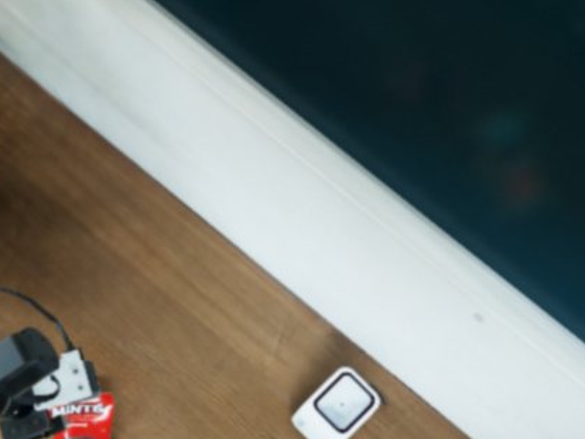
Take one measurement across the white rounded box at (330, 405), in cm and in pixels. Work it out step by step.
True size ≈ 8.8 cm
Edge pixels: (316, 391), (355, 430)
Apparent size = √((355 − 316)² + (430 − 391)²) = 55 px
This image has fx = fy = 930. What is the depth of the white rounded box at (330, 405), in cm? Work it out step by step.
Distance = focal length × true size ÷ apparent size = 930 × 8.8 ÷ 55 = 148.8 cm
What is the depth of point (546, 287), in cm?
120.8
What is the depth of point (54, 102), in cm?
165.3
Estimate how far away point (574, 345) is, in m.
1.246
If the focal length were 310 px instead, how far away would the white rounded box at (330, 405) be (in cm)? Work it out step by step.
Distance = focal length × true size ÷ apparent size = 310 × 8.8 ÷ 55 = 49.6 cm
